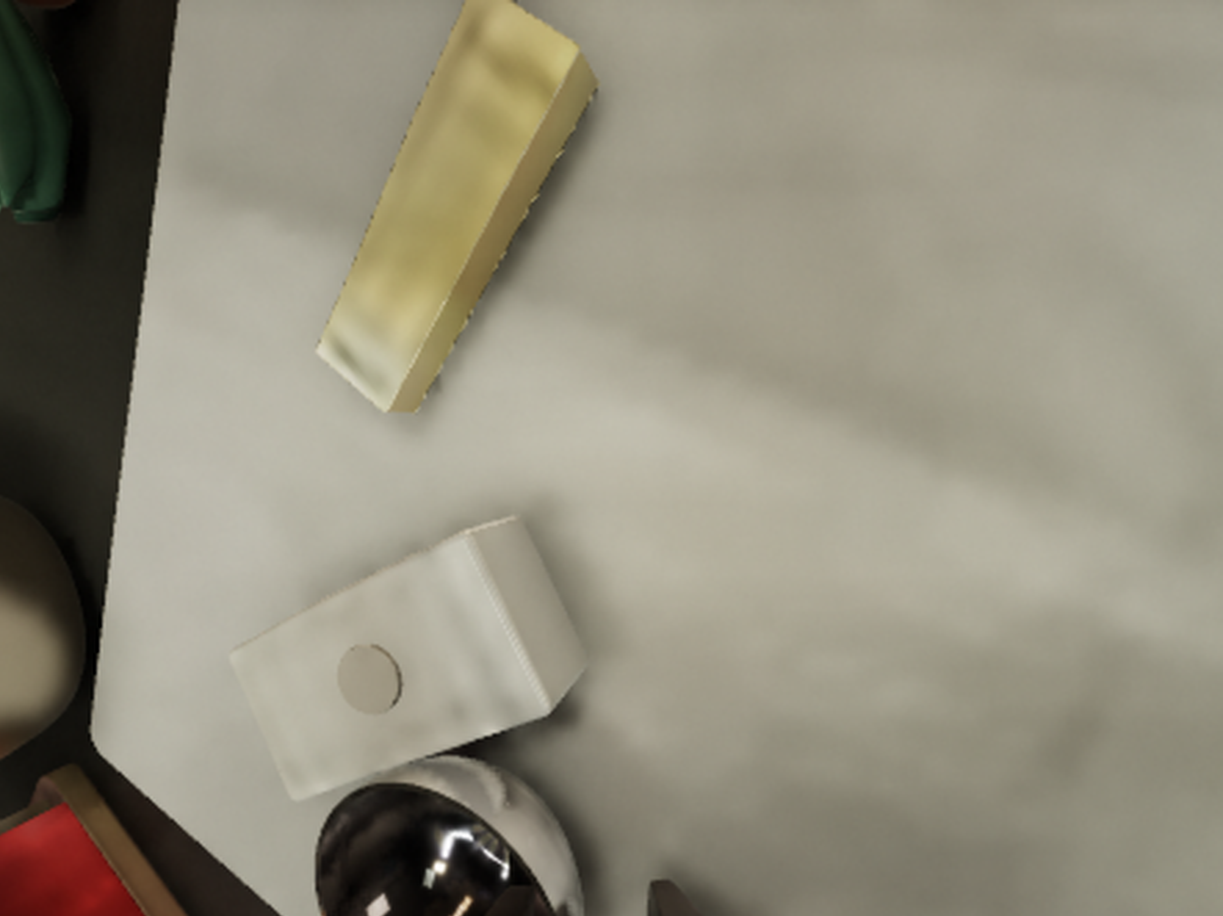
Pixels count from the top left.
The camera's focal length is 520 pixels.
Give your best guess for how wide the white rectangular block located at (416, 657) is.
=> ~3.8cm
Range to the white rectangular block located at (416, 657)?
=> ~10.4cm
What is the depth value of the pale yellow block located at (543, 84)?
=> ~9.3cm
